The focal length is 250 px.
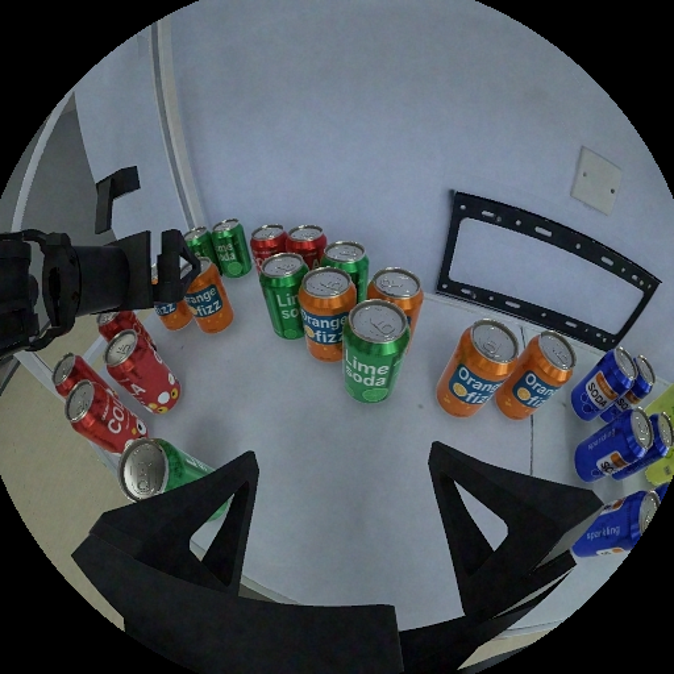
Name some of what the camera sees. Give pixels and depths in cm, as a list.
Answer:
- black wall bracket (591, 252): 24.5 cm
- blue can (595, 452): 16.2 cm
- green can (381, 323): 22.7 cm

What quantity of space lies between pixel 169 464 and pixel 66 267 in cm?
15.9

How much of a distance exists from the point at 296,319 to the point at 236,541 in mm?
279

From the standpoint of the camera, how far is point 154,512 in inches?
1.61

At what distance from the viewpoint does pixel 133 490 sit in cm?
12.0

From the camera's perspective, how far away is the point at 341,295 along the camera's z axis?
10.16 inches

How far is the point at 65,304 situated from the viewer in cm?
9.8

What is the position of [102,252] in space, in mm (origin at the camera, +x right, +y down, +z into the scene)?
(-185, -67, 127)

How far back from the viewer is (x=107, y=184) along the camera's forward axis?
123 mm

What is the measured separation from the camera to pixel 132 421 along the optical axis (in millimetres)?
223

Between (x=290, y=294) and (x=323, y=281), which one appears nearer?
(x=323, y=281)

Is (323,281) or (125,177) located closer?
(125,177)

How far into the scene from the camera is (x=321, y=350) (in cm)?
31.0

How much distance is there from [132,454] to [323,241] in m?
0.354

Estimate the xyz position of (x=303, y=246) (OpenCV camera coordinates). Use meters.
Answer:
(-0.049, -0.131, 0.346)

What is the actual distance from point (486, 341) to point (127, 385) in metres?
0.386

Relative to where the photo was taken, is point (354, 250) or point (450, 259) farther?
point (450, 259)

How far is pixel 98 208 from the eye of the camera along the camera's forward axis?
0.420ft
